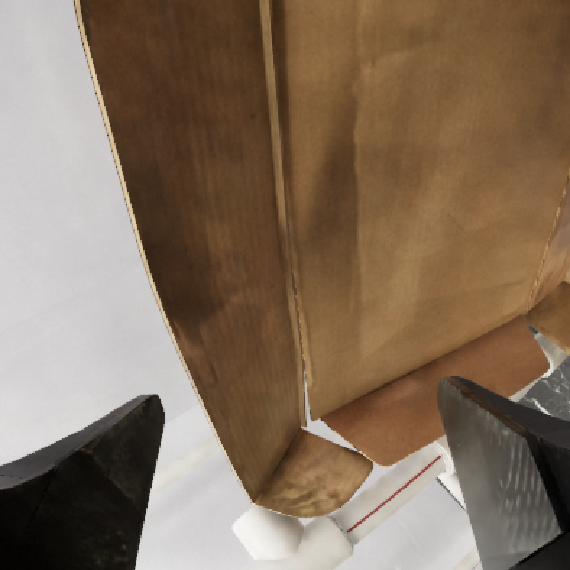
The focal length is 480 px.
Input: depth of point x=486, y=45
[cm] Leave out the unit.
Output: 16.9
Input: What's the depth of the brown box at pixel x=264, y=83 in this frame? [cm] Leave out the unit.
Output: 14.3
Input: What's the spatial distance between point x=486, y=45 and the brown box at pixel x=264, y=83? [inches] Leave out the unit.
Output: 3.9
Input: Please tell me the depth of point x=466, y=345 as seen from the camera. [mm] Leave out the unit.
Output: 312
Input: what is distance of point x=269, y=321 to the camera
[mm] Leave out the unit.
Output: 203
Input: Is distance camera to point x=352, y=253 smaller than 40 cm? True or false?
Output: true
